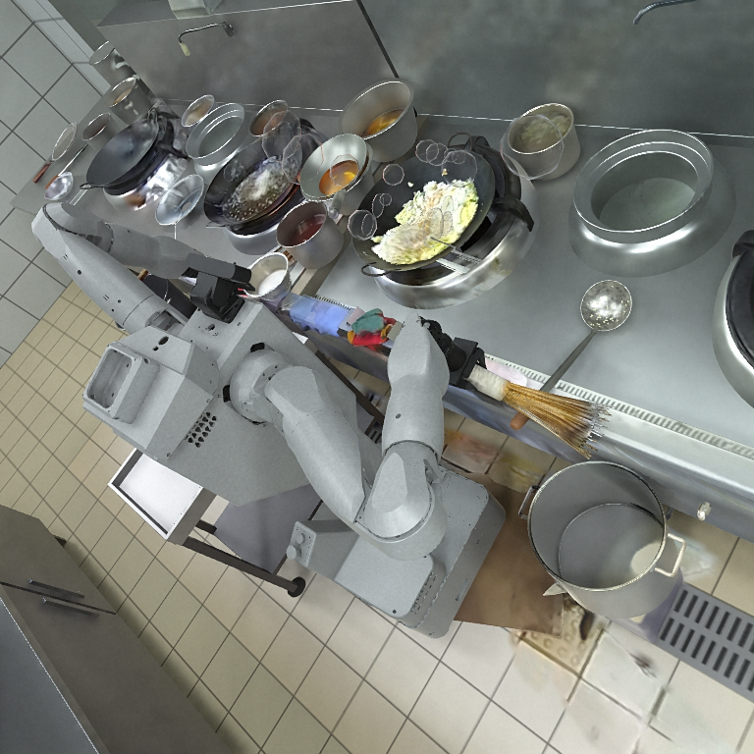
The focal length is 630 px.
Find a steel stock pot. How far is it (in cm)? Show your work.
Pixel: (625, 558)
Edges: (562, 469), (649, 611)
Apparent size = √((649 - 562)² + (611 - 469)²) = 167 px
True size ≈ 39.5 cm
Depth = focal length × true size / apparent size = 630 × 39.5 / 167 = 149.0 cm
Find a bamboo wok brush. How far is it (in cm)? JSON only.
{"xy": [550, 413], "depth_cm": 133.7}
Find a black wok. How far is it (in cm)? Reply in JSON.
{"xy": [483, 177], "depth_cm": 180.0}
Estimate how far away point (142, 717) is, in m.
1.90
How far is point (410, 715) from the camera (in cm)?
203.1
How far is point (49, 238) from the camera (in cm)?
149.6
